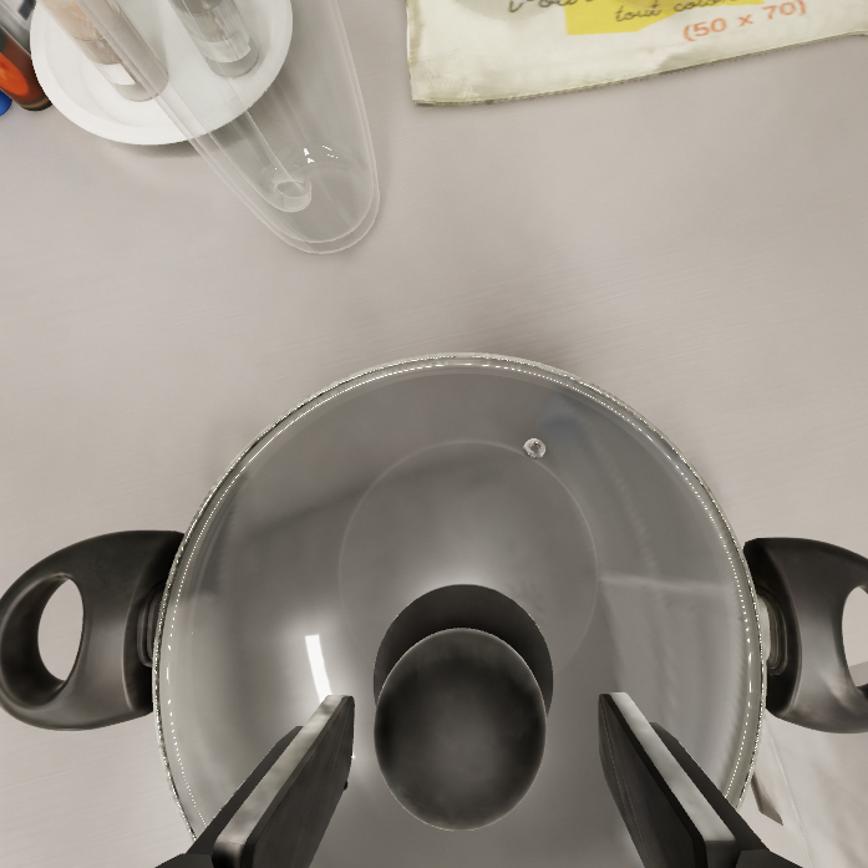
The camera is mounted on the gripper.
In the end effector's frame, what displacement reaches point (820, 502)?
11.1 inches to the right, 2.3 inches up and 5.6 inches forward.
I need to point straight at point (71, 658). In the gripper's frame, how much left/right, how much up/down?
12.0 inches to the left and 2.3 inches down.
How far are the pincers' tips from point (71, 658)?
About 13.5 inches.
